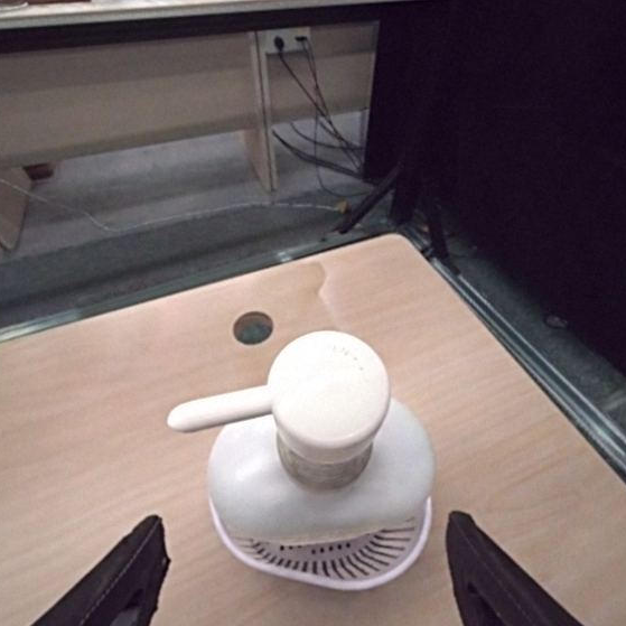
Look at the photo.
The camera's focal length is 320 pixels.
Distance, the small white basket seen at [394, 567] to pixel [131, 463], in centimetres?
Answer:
24.2
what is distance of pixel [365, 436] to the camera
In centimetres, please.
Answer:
7.3
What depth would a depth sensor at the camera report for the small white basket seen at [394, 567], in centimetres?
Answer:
18.3
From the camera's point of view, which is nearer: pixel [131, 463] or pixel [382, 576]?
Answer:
pixel [382, 576]
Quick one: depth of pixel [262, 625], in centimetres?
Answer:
23.4
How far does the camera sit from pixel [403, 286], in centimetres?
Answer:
42.7
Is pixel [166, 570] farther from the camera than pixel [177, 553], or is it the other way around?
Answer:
pixel [177, 553]
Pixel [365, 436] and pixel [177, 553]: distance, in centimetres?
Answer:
27.4
